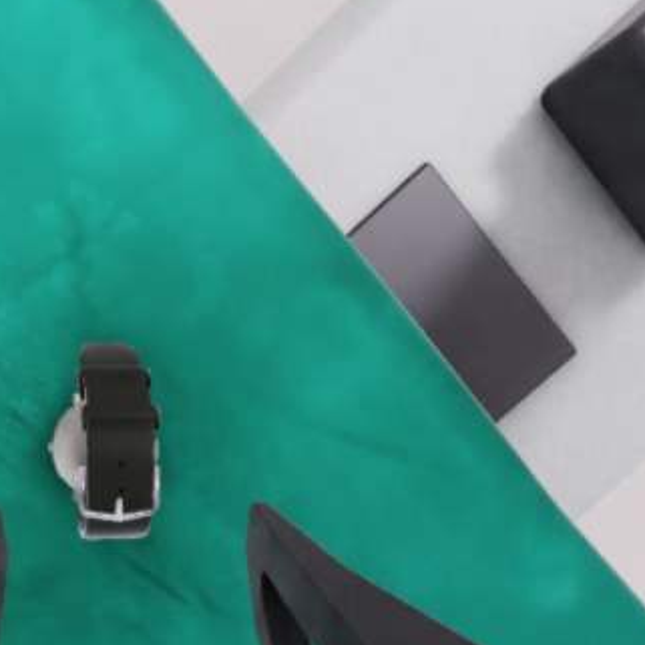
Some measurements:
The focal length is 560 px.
[request] Where along the depth axis is point <189, 294>, counting from the camera, in centimetres?
[reply] 20.6 cm
[request] Depth of point <631, 362> minus depth of point <236, 320>, in centimetres?
[reply] 35.8 cm
[request] Guess how far the black strap wristwatch at pixel <123, 441> is from the lens. (in centimetres)
[reply] 13.1 cm
[request] How far away does point <511, 366> sit from the point where this was shot, in centimetres?
[reply] 52.6 cm
[request] Determine whether point <593, 232> or point <396, 465> is closer to the camera.
[reply] point <396, 465>
